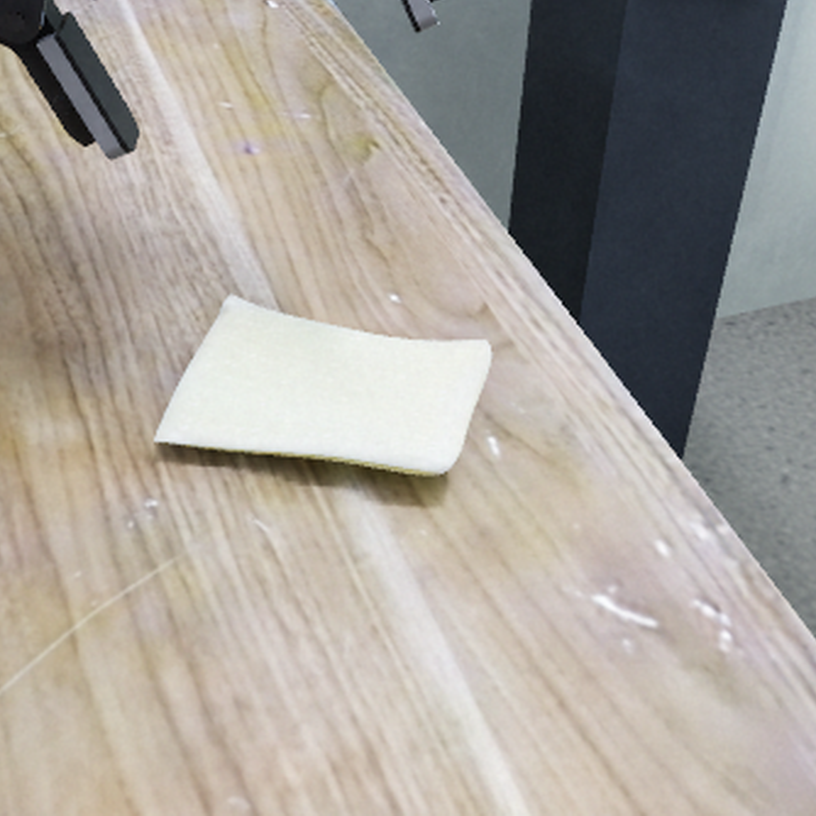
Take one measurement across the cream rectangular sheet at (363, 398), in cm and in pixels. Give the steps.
True size ≈ 10.2 cm
Edges: (188, 366), (471, 418)
Size in the image = √((471 - 188)² + (418 - 366)²) = 288 px
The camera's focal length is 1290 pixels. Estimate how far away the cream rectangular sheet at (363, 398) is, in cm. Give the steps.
Distance = focal length × true size / size in the image = 1290 × 10.2 / 288 = 45.7 cm
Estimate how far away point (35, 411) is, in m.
0.440
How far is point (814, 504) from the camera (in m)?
1.714
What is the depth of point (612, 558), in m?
0.420
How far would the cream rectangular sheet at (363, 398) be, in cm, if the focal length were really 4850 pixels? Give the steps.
Distance = focal length × true size / size in the image = 4850 × 10.2 / 288 = 171.8 cm
